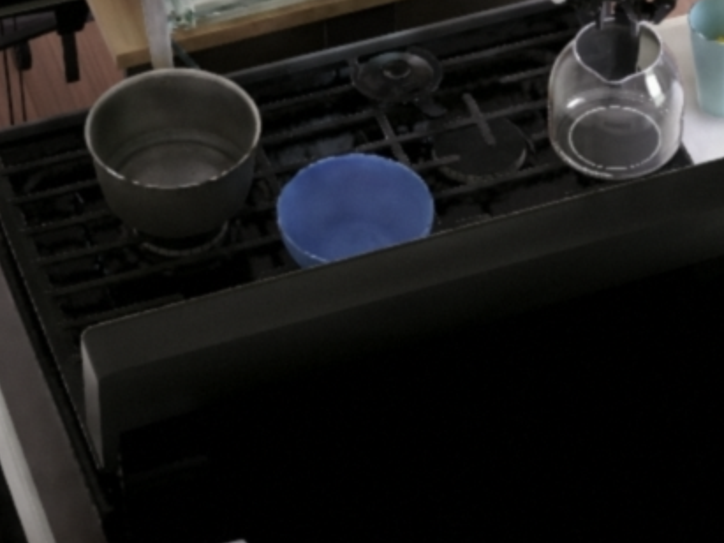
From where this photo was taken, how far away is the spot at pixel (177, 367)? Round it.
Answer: around 3.6 meters
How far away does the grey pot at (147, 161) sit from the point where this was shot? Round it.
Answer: around 4.2 meters
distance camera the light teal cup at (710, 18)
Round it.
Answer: around 4.2 meters
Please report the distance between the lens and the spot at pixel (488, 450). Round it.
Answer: around 3.9 meters
